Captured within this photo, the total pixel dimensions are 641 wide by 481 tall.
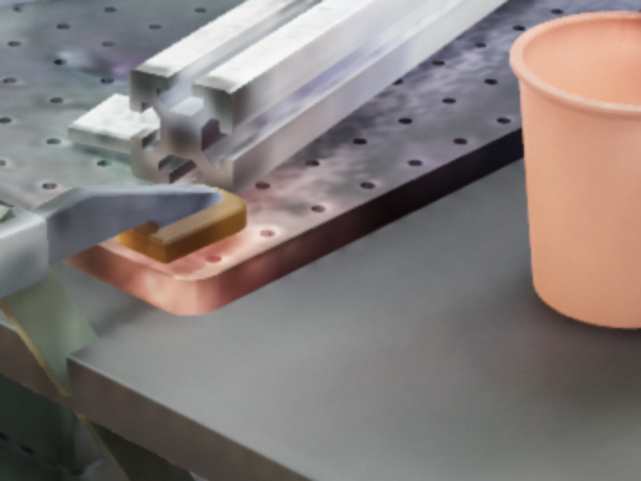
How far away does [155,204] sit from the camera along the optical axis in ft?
2.434

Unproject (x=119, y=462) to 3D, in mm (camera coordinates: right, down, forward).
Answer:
(-63, 69, 754)

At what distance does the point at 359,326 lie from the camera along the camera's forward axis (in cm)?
74.8

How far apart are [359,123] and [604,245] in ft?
0.500

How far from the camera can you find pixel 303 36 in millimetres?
803

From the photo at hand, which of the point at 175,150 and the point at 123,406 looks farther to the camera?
the point at 175,150

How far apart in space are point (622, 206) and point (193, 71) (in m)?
0.153

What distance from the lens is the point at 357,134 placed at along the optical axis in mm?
849

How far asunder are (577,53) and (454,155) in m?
0.080

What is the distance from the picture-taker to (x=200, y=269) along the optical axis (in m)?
0.754

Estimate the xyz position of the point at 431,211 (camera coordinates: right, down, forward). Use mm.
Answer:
(38, -10, 822)

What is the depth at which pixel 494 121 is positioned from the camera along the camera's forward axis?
861 millimetres

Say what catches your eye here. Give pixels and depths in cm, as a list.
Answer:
- salmon cup [605,249]: 73.1 cm

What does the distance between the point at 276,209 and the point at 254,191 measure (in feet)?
0.051

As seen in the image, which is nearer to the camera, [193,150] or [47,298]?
[47,298]

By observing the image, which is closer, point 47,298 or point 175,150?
point 47,298

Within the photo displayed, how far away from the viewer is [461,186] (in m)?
0.839

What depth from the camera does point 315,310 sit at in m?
0.757
